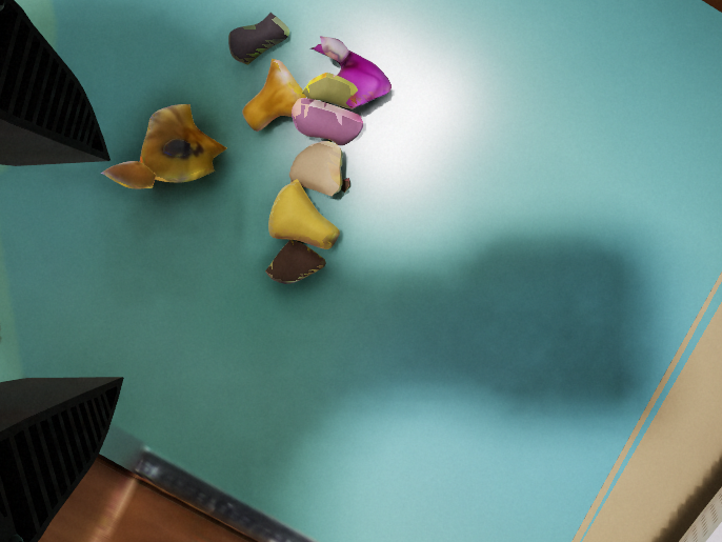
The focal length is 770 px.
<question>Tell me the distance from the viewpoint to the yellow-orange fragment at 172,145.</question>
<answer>228 millimetres.</answer>
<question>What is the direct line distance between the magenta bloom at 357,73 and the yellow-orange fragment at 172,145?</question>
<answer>58 millimetres.</answer>
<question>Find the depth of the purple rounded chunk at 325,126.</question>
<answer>224 millimetres.</answer>
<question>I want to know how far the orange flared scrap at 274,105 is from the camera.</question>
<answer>224 millimetres.</answer>
